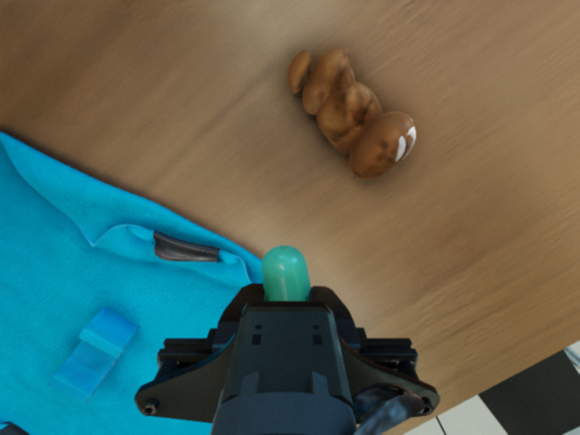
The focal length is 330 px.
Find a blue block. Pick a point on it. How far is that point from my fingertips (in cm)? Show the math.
Where the fingertips would meet: at (287, 300), depth ≈ 17.4 cm
Blue block: at (93, 336), depth ≈ 22.5 cm
Ahead = object depth - fingertip depth = 22.5 - 17.4 = 5.1 cm
Right of the fingertips ≈ -13.1 cm
Down from the fingertips ≈ 3.7 cm
Total distance = √(ahead² + right² + down²) = √(5.1² + (-13.1)² + 3.7²) = 14.5 cm
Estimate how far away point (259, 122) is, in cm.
21.3
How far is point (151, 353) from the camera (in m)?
0.27
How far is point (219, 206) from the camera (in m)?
0.23
